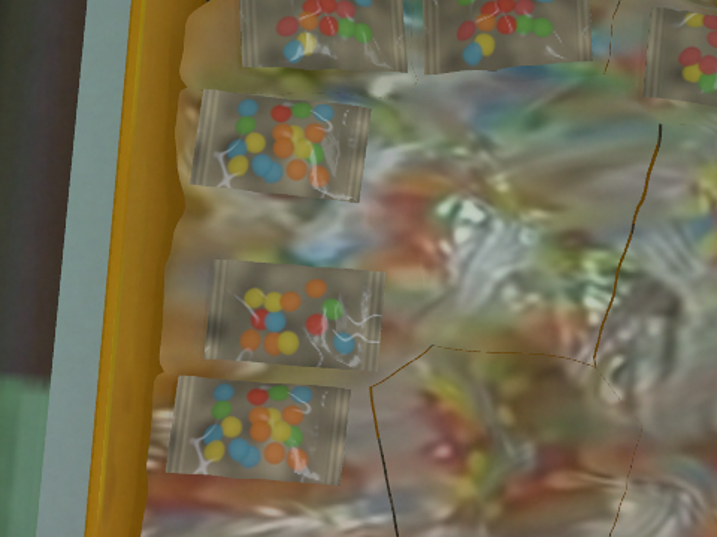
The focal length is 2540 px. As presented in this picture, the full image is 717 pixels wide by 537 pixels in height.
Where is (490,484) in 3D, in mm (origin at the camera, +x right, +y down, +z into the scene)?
(24, 40, 466)

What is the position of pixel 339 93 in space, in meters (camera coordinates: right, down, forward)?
(-0.004, -0.034, 0.484)

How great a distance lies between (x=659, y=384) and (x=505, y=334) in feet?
0.102

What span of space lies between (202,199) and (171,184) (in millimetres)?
17

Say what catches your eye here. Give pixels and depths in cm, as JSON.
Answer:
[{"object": "sachet", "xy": [244, 437], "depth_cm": 45.9}]

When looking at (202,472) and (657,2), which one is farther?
(657,2)

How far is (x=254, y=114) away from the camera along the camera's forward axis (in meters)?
0.475

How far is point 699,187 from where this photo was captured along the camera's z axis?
1.560ft

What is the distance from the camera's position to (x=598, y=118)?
48.3cm

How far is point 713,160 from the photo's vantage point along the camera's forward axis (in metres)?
0.477

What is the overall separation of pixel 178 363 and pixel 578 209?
0.081 metres

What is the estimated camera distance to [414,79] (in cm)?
48.8

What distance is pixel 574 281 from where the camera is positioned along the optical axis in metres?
0.476

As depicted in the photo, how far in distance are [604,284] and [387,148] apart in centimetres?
4.8

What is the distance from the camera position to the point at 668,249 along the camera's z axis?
1.565 ft

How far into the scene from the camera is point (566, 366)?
47.4 centimetres
